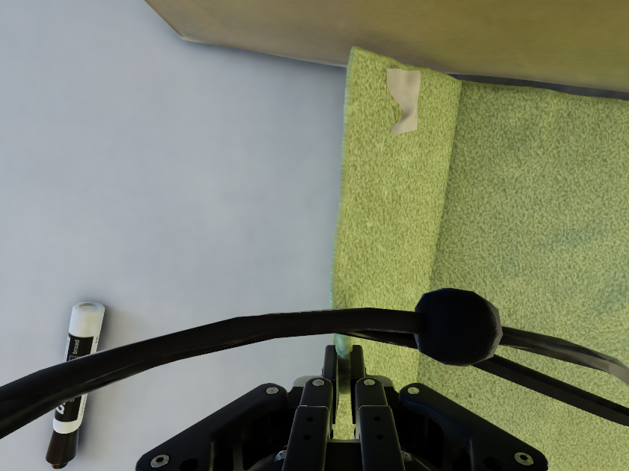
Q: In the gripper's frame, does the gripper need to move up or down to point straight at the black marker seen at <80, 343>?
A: It's down.
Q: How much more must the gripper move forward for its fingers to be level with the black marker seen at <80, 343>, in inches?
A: 2.0 inches or so.
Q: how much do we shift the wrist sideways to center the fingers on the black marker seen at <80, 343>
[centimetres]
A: Best guess: 17.4 centimetres to the left.
